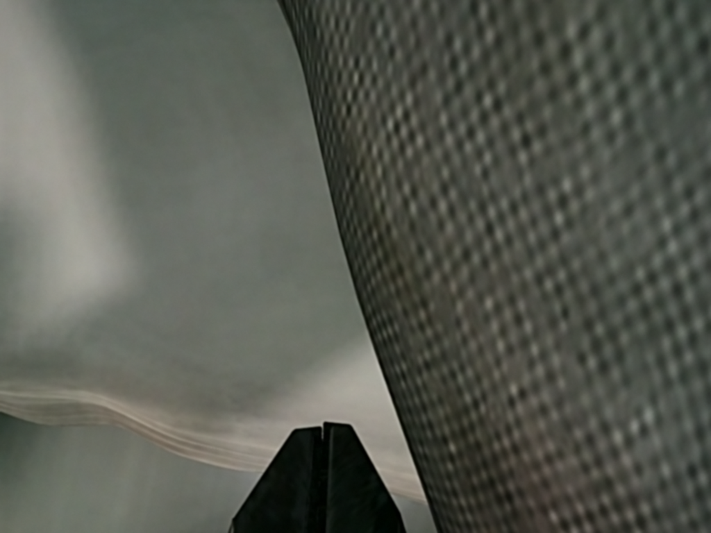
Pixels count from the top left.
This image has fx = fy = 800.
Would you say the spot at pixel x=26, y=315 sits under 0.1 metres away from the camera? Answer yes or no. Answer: No
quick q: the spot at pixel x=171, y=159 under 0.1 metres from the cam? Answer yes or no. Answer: No
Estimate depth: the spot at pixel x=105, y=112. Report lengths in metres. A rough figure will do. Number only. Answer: 0.26
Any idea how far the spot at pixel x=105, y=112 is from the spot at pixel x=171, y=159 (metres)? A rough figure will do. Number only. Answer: 0.03
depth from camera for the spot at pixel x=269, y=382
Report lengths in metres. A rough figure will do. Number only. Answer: 0.27
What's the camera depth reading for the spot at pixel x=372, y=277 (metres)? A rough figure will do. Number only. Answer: 0.07
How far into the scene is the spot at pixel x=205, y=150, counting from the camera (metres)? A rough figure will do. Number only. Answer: 0.27
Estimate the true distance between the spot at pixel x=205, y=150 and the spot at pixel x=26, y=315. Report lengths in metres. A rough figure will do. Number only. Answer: 0.08
